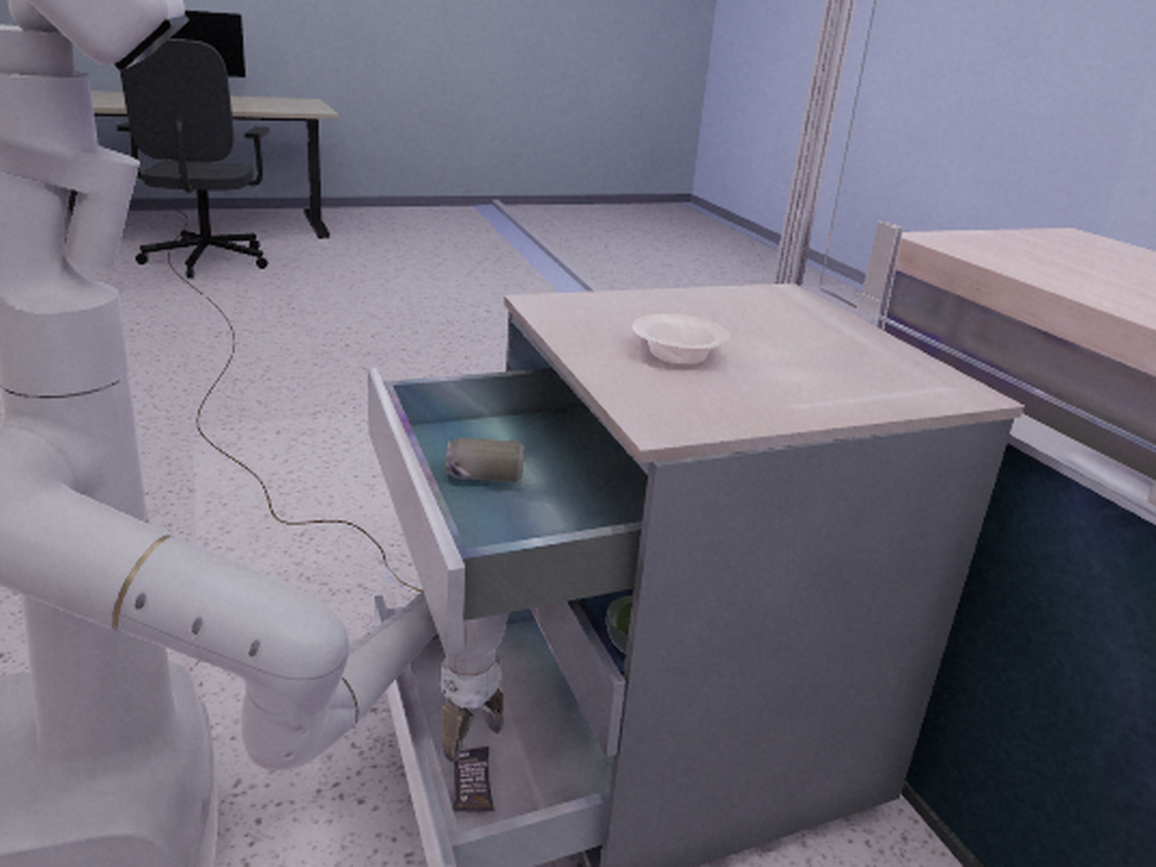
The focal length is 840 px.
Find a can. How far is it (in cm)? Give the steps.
Pixel: (496, 455)
Opposite edges: (445, 456), (523, 462)
Apparent span = sqrt((523 - 445)**2 + (462 - 456)**2) = 78 px
Physical span ~ 12.2 cm
Distance = focal length * physical span / apparent span = 840 * 12.2 / 78 = 131.4 cm
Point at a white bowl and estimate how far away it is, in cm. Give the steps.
Pixel: (681, 332)
Opposite edges: (645, 338), (729, 338)
Apparent span = 729 - 645 = 84 px
Physical span ~ 13.5 cm
Distance = focal length * physical span / apparent span = 840 * 13.5 / 84 = 135.0 cm
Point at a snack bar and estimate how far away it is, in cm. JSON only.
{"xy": [478, 790], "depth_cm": 138.5}
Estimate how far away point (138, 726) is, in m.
1.20
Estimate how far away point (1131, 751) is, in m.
1.21
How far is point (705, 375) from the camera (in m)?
1.28
